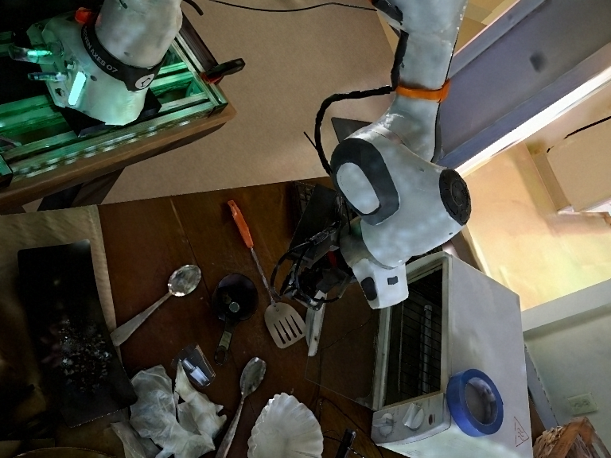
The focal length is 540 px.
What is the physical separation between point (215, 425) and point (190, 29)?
82.4 centimetres

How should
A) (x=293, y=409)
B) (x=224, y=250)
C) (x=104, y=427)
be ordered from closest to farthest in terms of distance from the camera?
(x=104, y=427) < (x=293, y=409) < (x=224, y=250)

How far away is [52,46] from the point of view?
0.867 meters

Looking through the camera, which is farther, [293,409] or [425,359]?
[425,359]

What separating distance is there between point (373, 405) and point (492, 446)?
21.9 centimetres

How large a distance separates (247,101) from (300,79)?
39.5cm

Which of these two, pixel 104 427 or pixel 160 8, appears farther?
pixel 104 427

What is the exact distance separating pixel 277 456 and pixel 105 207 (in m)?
0.508

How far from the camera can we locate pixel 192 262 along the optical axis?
0.972m

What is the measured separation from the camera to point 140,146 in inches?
40.32

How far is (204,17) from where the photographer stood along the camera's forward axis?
241.9 centimetres

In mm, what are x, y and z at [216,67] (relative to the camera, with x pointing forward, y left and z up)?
(1145, 187, 341)

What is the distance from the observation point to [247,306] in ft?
3.233

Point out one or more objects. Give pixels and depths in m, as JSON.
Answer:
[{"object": "spoon", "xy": [184, 274], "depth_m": 0.946}, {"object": "blue tape roll", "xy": [491, 418], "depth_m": 0.918}, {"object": "white crumpled cloth", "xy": [148, 414], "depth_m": 0.795}, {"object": "black cup", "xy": [243, 290], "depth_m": 0.993}, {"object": "dark tray", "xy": [72, 348], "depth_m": 0.787}]

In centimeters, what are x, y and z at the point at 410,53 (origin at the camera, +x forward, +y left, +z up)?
(67.6, -13.1, 21.8)

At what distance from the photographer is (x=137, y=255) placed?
91.7 cm

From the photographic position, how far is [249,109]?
92.05 inches

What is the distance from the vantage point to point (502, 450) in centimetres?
93.1
